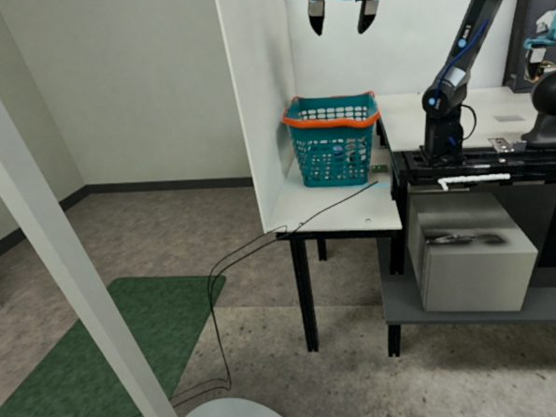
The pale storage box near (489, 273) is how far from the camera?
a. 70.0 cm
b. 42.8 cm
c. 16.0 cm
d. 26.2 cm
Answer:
a
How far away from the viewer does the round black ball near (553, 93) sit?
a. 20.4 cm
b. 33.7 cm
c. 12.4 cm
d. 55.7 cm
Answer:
d
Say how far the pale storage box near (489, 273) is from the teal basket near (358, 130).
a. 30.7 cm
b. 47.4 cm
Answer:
b
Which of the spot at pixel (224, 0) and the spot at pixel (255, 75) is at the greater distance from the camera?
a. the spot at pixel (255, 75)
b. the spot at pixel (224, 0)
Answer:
a
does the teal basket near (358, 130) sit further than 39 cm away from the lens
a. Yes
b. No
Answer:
a
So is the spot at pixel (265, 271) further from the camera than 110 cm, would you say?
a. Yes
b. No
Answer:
a
